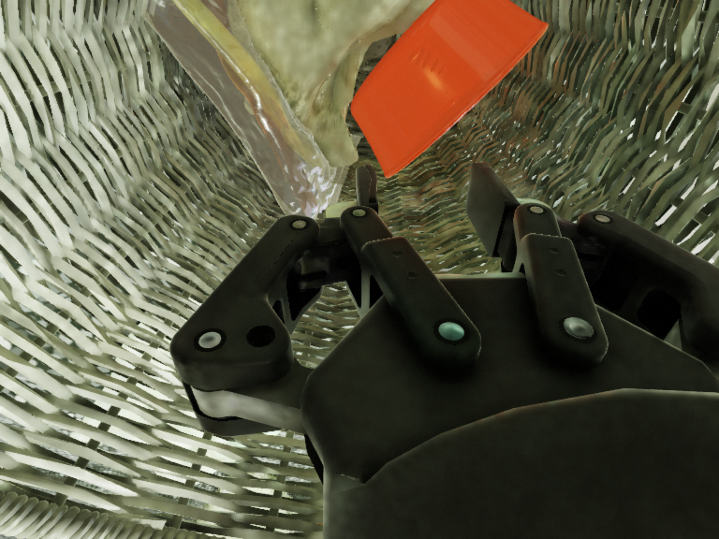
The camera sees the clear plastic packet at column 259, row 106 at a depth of 198 millimeters.
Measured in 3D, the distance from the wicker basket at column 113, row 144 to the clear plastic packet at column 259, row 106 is 69 millimeters.
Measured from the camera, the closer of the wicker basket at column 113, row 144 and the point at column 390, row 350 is the point at column 390, row 350.
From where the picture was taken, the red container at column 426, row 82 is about 188 millimeters away.
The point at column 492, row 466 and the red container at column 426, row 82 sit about 185 millimeters from each other.
